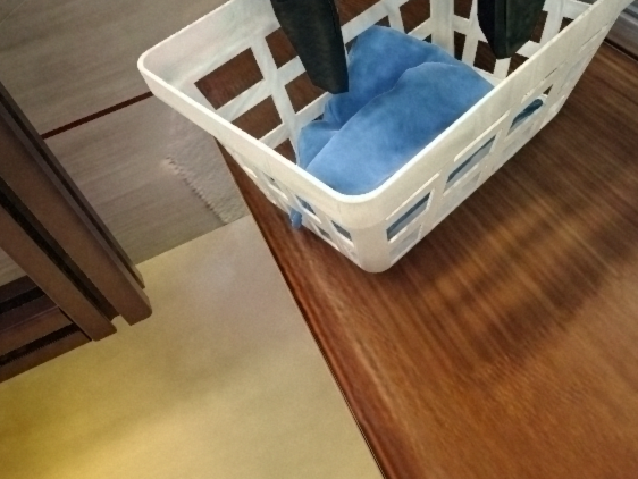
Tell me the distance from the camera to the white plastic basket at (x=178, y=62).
approx. 18.5 cm
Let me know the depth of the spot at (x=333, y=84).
approx. 18.0 cm
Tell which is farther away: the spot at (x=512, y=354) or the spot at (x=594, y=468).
the spot at (x=512, y=354)
